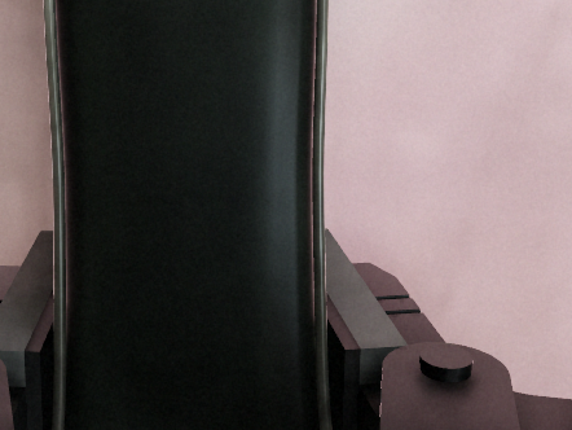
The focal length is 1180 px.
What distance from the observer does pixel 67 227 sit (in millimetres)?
119

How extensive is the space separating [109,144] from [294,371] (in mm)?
30

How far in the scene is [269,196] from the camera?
11.9 cm

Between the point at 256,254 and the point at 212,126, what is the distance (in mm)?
14

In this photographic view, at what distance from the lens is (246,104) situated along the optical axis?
0.387 feet

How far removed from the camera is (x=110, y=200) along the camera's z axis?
0.12 m

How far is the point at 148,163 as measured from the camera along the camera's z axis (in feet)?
0.39

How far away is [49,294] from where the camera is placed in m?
0.13

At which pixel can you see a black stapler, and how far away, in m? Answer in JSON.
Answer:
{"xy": [223, 132], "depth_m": 0.118}

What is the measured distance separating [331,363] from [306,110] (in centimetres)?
2.7

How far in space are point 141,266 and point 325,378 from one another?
0.02 metres

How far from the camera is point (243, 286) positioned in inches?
4.71

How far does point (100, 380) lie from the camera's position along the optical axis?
11.9cm

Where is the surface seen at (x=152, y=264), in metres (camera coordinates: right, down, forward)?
(-0.013, 0.005, 0.118)

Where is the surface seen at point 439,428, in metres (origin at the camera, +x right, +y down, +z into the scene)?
(0.013, 0.018, 0.106)
